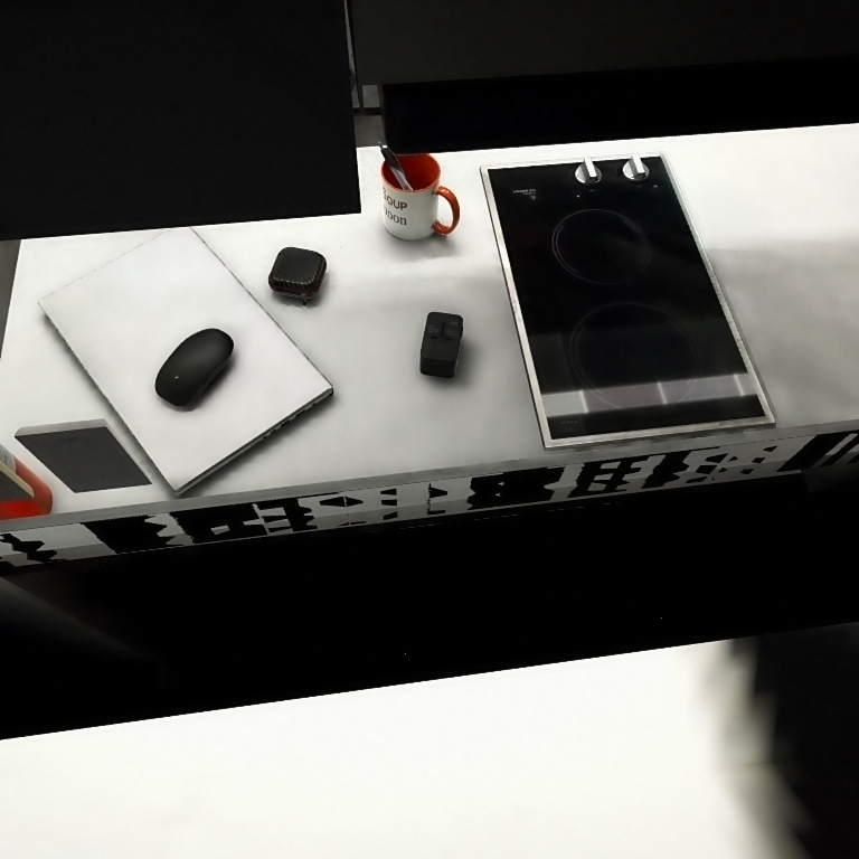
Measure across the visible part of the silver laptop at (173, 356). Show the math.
True span ≈ 23.0 cm
Opposite edges: (109, 402), (254, 298)
Span in the image = √((254 − 109)² + (402 − 298)²) = 178 px
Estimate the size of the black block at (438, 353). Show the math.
True span ≈ 8.6 cm
Opposite edges: (435, 376), (446, 313)
Span in the image = √((446 − 435)² + (376 − 313)²) = 64 px
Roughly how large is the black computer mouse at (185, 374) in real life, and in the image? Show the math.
True span ≈ 11.4 cm
Opposite edges: (164, 399), (223, 331)
Span in the image = √((223 − 164)² + (399 − 331)²) = 90 px
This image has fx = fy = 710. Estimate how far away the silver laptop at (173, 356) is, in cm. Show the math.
Depth = focal length × true span / span in the image = 710 × 23.0 / 178 = 91.7 cm
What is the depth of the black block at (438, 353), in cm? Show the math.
Depth = focal length × true span / span in the image = 710 × 8.6 / 64 = 95.4 cm
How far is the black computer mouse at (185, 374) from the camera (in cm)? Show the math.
Depth = focal length × true span / span in the image = 710 × 11.4 / 90 = 89.9 cm
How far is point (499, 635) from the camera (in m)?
1.637
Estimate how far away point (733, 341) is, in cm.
96.5
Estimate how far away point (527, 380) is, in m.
0.936
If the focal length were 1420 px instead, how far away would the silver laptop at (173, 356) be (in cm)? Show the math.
Depth = focal length × true span / span in the image = 1420 × 23.0 / 178 = 183.5 cm
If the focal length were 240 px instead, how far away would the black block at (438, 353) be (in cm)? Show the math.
Depth = focal length × true span / span in the image = 240 × 8.6 / 64 = 32.2 cm
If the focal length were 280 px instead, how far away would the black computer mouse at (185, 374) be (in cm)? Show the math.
Depth = focal length × true span / span in the image = 280 × 11.4 / 90 = 35.5 cm
